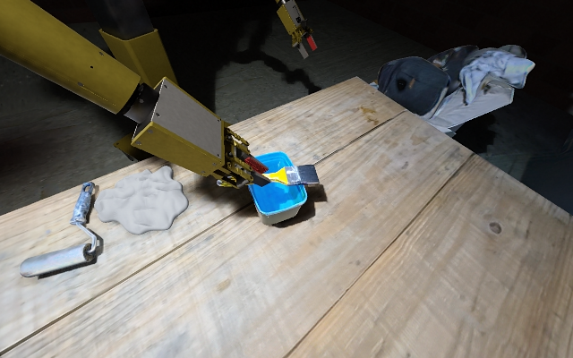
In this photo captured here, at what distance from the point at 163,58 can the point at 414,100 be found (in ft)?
3.771

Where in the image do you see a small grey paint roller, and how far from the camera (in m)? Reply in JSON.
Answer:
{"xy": [28, 267], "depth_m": 0.323}

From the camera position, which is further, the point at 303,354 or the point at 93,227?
the point at 93,227

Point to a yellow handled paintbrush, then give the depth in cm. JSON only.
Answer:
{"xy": [290, 179], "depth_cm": 38.1}

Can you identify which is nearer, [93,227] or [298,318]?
[298,318]

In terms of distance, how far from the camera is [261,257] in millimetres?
401

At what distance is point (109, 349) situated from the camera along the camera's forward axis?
30.4 centimetres

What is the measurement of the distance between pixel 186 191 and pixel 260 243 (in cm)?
22.7

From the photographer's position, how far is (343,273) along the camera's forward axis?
0.398 m

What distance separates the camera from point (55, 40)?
14.7cm

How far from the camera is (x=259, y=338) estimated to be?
0.327 m

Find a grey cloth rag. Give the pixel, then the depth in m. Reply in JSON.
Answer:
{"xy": [142, 203], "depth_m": 0.417}

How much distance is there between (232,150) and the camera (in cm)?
30.2

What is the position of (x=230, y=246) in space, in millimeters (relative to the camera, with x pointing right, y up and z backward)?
(-121, -146, -407)

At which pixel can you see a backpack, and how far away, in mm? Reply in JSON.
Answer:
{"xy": [425, 84], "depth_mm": 870}

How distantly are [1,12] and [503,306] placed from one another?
79.3 centimetres

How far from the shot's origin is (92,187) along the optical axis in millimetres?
439

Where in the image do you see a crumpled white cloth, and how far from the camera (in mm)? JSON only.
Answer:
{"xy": [513, 58], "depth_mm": 741}

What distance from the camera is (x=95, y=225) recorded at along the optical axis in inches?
15.98

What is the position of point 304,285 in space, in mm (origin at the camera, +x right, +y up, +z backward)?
(37, -213, -379)

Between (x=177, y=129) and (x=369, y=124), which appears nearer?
(x=177, y=129)

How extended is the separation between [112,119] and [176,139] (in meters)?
1.885
